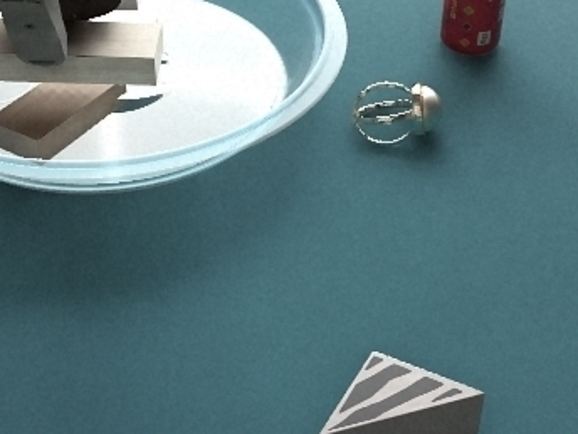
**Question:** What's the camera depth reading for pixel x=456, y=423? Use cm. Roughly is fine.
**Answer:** 40 cm

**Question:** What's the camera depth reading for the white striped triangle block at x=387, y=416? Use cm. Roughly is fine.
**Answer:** 38 cm

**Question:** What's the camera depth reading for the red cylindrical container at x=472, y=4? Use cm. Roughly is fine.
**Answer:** 58 cm

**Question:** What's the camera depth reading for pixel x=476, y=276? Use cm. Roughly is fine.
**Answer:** 48 cm

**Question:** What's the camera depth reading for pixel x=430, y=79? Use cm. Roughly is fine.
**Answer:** 59 cm

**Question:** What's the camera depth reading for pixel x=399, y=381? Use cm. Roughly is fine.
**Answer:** 39 cm

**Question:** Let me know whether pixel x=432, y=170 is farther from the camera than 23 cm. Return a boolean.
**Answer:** true

